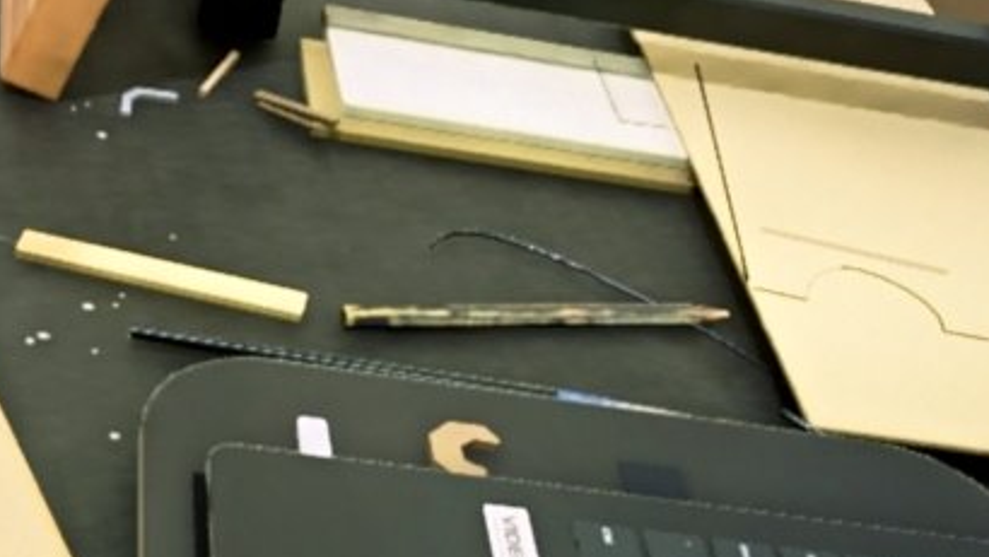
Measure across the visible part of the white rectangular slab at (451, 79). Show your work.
Actual size ~ 12.9 cm
Endpoints: (328, 59), (670, 116)
Size in the image = sqrt((670 - 328)**2 + (116 - 59)**2) = 347 px
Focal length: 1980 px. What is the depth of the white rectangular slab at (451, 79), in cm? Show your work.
Distance = focal length * actual size / size in the image = 1980 * 12.9 / 347 = 73.6 cm
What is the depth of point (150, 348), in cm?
56.9
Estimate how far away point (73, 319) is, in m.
0.57
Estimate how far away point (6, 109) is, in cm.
65.6
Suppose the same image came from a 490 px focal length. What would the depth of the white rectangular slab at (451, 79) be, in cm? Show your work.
Distance = focal length * actual size / size in the image = 490 * 12.9 / 347 = 18.2 cm
